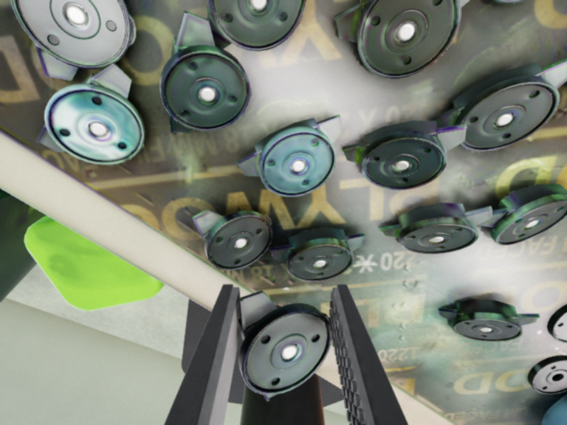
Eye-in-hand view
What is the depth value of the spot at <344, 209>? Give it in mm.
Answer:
~185mm.
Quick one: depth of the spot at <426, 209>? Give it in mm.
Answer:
~172mm.
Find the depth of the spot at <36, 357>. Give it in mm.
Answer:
~1275mm.
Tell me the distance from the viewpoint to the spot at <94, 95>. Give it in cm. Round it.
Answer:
~14cm.
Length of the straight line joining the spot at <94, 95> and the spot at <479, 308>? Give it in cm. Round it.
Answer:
~28cm.
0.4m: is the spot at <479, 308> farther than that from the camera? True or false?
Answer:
False.
